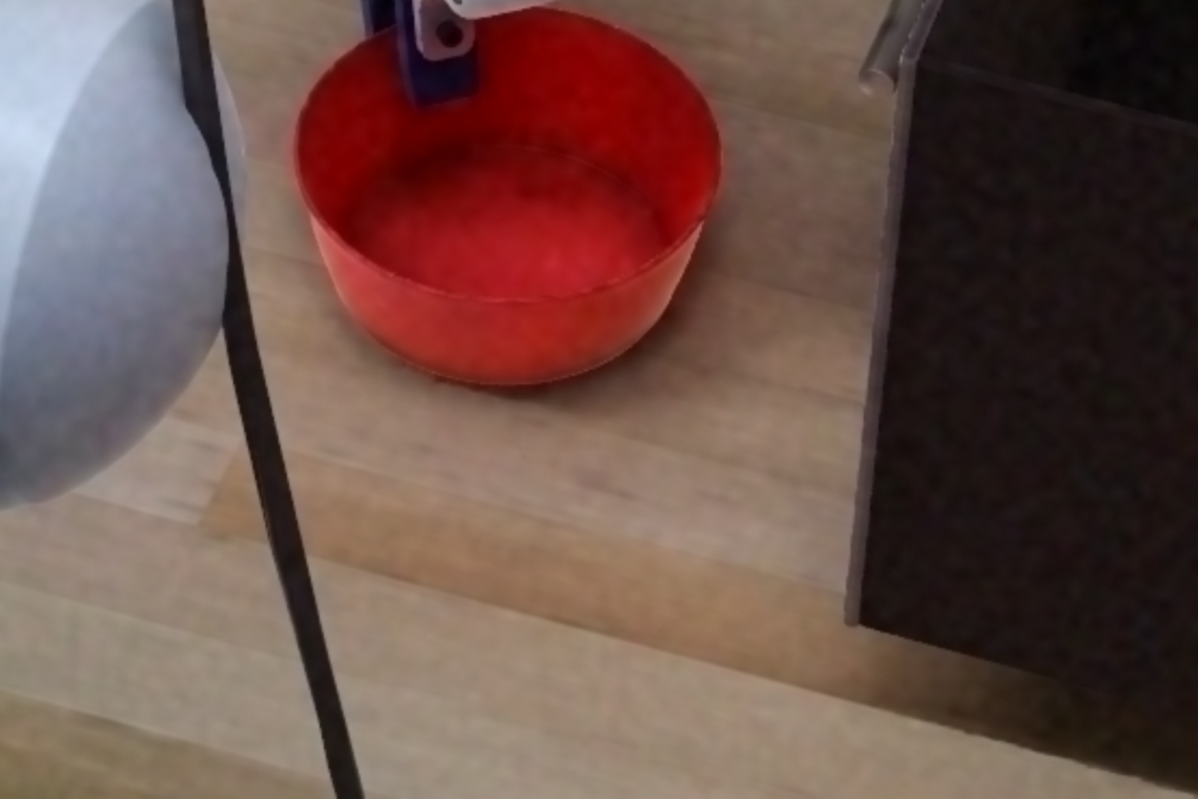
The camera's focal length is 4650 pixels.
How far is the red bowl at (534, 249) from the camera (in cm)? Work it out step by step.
Actual size ~ 11.5 cm
Opposite edges: (310, 223), (720, 171)
Size in pixels = sqrt((720 - 310)**2 + (223 - 171)**2) = 413 px
Depth = focal length * actual size / size in pixels = 4650 * 11.5 / 413 = 129.5 cm
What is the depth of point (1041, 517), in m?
1.127
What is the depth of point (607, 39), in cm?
131.9
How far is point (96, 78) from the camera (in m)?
0.789
